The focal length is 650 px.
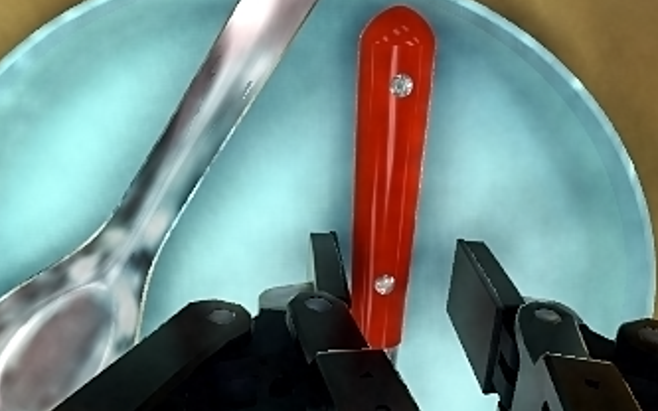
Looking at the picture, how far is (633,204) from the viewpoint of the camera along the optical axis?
15.7cm

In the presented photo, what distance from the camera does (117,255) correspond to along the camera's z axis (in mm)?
168

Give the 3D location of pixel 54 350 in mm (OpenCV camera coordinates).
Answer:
(-74, 39, 175)

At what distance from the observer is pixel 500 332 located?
13.9cm

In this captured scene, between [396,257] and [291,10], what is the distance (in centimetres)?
6.7

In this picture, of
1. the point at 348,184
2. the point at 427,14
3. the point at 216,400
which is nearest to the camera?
the point at 216,400

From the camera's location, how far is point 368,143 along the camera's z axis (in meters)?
0.153

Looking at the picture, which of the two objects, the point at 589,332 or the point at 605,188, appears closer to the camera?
the point at 589,332

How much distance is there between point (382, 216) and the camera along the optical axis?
0.519 ft

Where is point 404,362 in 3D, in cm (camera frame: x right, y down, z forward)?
(2.2, 4.6, 19.3)

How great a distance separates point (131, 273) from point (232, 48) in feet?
0.229

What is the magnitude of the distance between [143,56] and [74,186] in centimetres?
3.9

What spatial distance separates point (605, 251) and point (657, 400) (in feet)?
0.195

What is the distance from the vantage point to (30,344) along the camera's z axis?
0.571ft

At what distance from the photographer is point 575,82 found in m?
0.142

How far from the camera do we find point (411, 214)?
0.527 feet

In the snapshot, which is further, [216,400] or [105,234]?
[105,234]
